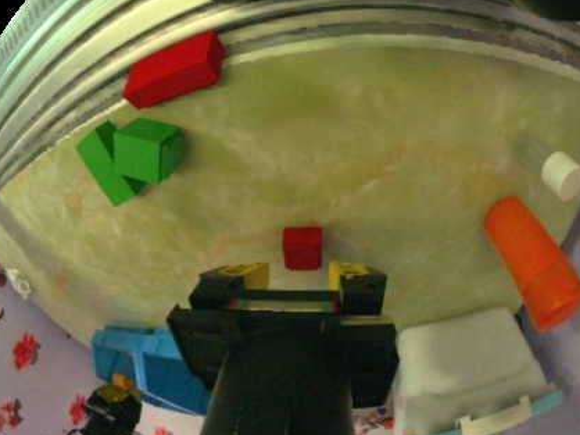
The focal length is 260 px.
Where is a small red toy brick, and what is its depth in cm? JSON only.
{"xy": [310, 238], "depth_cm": 21.1}
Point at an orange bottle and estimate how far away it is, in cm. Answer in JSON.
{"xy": [509, 220], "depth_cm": 17.8}
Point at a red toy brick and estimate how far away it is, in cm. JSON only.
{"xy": [203, 50], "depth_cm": 11.0}
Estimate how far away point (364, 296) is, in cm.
11.9
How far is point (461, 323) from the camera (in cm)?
32.4
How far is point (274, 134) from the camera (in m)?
0.17
